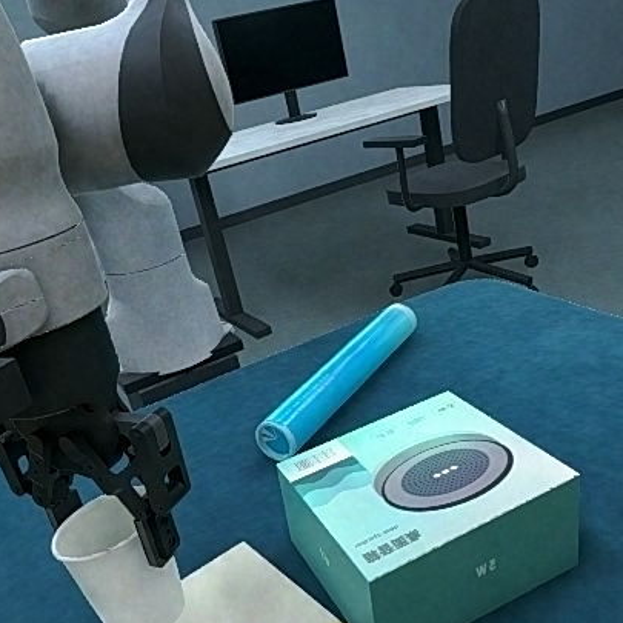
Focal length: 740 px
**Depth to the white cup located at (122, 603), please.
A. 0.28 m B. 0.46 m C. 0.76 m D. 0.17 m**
B.

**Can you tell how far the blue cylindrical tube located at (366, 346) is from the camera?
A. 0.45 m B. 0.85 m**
B.

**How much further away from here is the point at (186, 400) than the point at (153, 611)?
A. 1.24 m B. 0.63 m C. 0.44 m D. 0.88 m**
C.

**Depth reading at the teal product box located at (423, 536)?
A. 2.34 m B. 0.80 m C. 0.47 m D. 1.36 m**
C.

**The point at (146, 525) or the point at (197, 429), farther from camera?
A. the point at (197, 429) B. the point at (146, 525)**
A.

